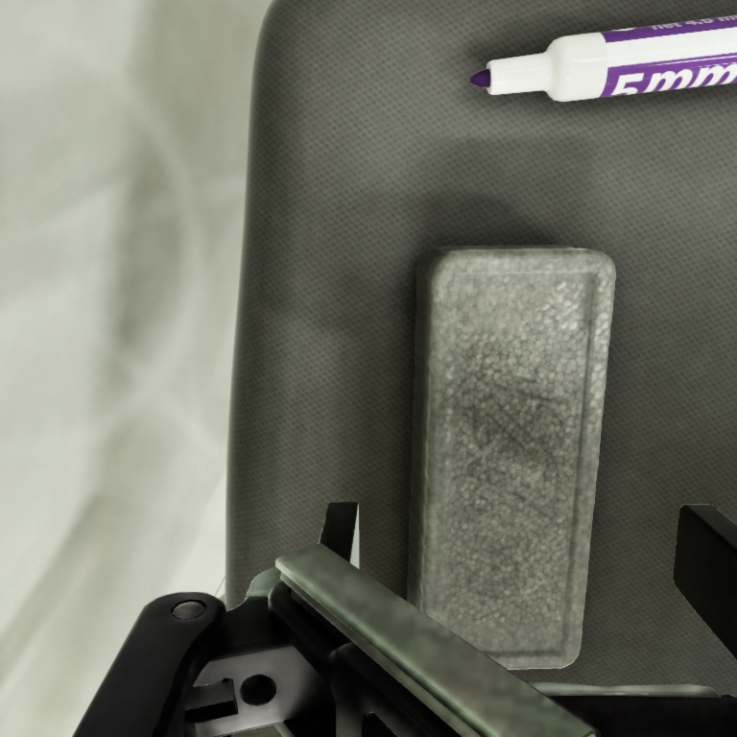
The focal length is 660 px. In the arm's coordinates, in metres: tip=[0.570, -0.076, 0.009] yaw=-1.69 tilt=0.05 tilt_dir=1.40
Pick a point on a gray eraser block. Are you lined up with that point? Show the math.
Gray eraser block: pixel (530, 419)
Spot straight below the gripper: (498, 490)
Offset right in the picture ≈ 0.009 m
Offset up in the picture ≈ 0.021 m
Picture right, in the arm's axes = (cos(yaw), sin(yaw)) = (cos(-1.69), sin(-1.69)) = (-0.119, -0.993)
Picture up, in the arm's axes = (-sin(yaw), cos(yaw)) = (0.993, -0.119)
Move = offset right * picture right + offset up * picture up = 0.009 * (-0.119, -0.993) + 0.021 * (0.993, -0.119) = (0.020, -0.011) m
Goal = tip + move = (0.570, -0.076) + (0.020, -0.011) = (0.590, -0.087) m
Distance to move = sqrt(0.020^2 + (-0.011)^2) = 0.023 m
Lined up (within 0.02 m)? 0.023 >= 0.02, so no
